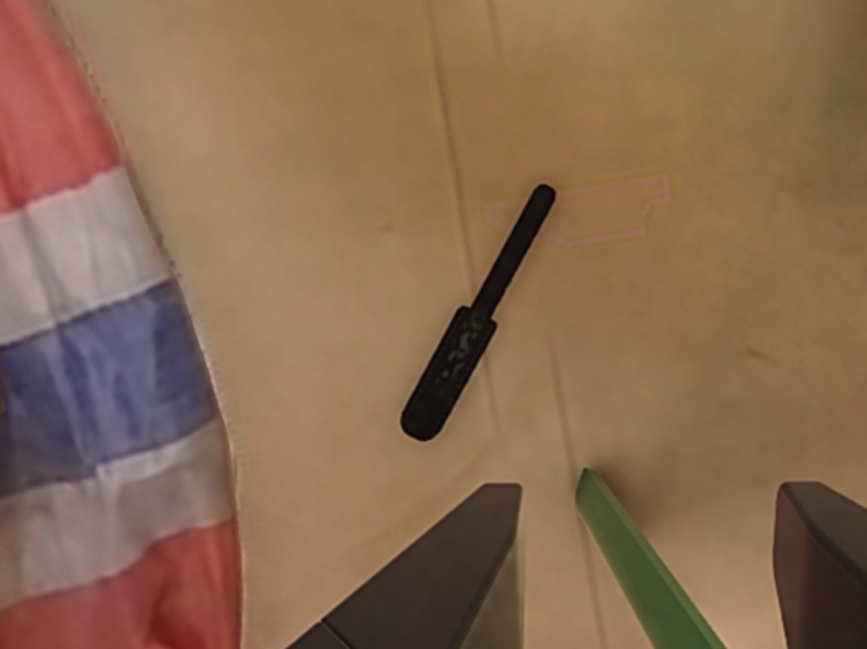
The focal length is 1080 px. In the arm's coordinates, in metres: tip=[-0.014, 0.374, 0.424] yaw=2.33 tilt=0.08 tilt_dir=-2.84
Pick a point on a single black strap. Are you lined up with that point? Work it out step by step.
Single black strap: at (453, 378)
Going straight down, the gripper lands at: (554, 148)
Offset right in the picture ≈ -0.046 m
Offset up in the picture ≈ -0.099 m
Picture right, in the arm's axes = (cos(yaw), sin(yaw)) = (cos(2.33), sin(2.33)) = (-0.688, 0.725)
Picture up, in the arm's axes = (-sin(yaw), cos(yaw)) = (-0.725, -0.688)
Move = offset right * picture right + offset up * picture up = -0.046 * (-0.688, 0.725) + (-0.099) * (-0.725, -0.688) = (0.103, 0.035) m
Target = tip + move = (-0.014, 0.374) + (0.103, 0.035) = (0.089, 0.409) m
Length of the move = sqrt(0.103^2 + 0.035^2) = 0.109 m
Lined up (within 0.02 m)? 0.109 >= 0.02, so no
